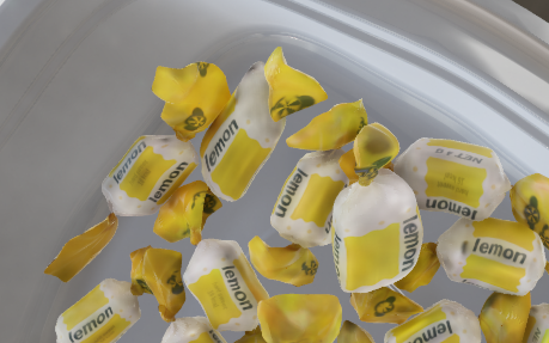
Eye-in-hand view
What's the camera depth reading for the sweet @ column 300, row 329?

14.0 cm

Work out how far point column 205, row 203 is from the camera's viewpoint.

16.9 cm

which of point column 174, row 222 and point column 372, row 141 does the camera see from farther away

point column 174, row 222

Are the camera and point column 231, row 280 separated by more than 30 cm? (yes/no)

no

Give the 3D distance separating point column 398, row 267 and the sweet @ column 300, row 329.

2.7 cm

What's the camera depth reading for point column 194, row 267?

16.0 cm

